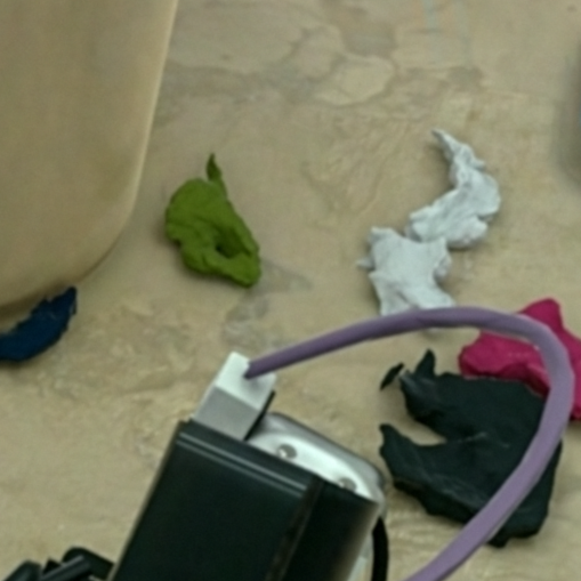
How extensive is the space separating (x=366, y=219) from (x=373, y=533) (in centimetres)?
46.2

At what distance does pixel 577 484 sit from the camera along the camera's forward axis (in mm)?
1210

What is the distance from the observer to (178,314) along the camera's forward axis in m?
1.246

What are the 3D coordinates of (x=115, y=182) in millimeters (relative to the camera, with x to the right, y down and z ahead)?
(-66, -41, 1222)

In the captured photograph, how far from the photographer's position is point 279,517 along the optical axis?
2.601ft

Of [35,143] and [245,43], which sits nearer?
[35,143]

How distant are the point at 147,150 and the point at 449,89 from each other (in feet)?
0.470

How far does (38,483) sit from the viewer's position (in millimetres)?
1168

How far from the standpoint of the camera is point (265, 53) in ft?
4.512

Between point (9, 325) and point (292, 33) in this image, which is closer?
point (9, 325)

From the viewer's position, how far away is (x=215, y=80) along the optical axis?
4.449ft

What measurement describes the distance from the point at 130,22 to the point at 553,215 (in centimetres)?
24.7

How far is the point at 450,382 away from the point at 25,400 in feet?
0.532

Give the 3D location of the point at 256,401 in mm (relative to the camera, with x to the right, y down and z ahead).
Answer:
(-10, 31, 905)

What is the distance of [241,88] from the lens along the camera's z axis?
135.5 cm

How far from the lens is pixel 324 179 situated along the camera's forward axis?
4.329 feet

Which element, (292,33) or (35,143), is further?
(292,33)
